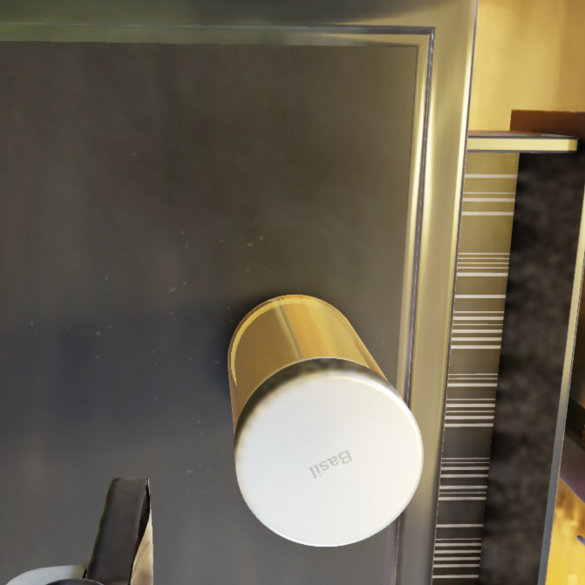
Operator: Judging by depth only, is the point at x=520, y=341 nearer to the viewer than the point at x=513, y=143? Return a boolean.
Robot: false
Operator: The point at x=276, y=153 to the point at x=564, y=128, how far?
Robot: Around 23.2 inches.
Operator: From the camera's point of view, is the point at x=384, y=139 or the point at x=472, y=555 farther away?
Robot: The point at x=472, y=555 is the farther one.
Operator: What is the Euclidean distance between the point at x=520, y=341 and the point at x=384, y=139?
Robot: 25.9 inches
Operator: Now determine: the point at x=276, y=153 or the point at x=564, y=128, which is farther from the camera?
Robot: I'd go with the point at x=564, y=128.
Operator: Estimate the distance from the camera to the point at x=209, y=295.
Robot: 11.0 inches or so.
